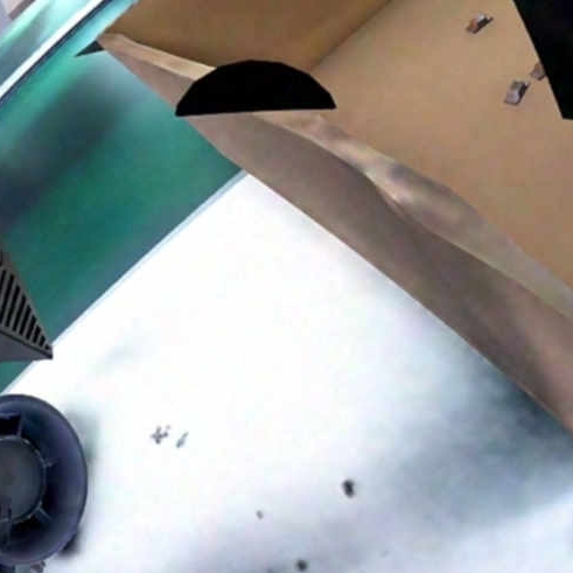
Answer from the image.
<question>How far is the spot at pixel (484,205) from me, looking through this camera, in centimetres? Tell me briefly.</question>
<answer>Its depth is about 17.3 centimetres.</answer>
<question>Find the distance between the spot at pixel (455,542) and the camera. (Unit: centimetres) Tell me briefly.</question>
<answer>I'd estimate 12.9 centimetres.</answer>
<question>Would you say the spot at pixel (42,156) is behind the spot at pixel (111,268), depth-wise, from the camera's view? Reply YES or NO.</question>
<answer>YES.</answer>
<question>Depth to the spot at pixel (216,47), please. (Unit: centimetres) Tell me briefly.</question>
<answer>It's about 22.5 centimetres away.</answer>
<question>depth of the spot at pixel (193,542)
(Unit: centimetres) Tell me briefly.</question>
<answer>Looks like 16.3 centimetres.</answer>
